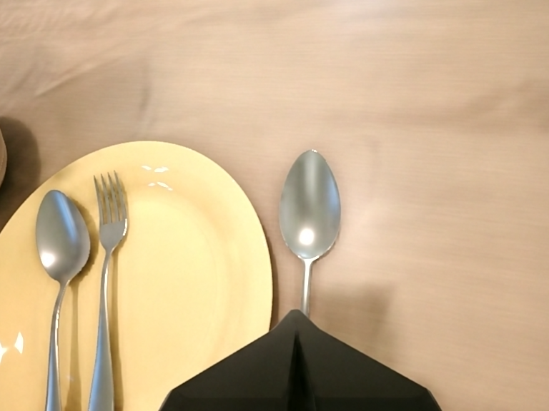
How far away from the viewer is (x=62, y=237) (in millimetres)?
219

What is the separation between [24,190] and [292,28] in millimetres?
285

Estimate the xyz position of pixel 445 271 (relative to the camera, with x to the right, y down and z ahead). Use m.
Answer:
(0.106, 0.041, 0.153)

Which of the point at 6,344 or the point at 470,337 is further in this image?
the point at 6,344

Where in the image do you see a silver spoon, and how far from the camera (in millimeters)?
[316,187], 177 millimeters

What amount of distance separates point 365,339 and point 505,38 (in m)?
0.240

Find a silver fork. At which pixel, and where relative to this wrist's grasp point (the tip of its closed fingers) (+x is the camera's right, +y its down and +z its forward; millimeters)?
(102, 360), offset (-120, 50, 66)

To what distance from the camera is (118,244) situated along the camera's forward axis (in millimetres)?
207

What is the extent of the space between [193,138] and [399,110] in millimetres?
167

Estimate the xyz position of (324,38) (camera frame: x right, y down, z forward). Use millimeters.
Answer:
(45, -145, 224)

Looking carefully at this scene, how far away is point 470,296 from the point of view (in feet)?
0.481

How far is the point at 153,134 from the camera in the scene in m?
0.239

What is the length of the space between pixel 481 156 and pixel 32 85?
42.6cm

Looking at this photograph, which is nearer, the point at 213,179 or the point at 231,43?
the point at 213,179

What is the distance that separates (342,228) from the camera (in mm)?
176

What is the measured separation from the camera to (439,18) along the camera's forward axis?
202mm

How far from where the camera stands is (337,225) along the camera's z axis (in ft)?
0.557

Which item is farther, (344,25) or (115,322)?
(344,25)

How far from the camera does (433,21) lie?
202 mm
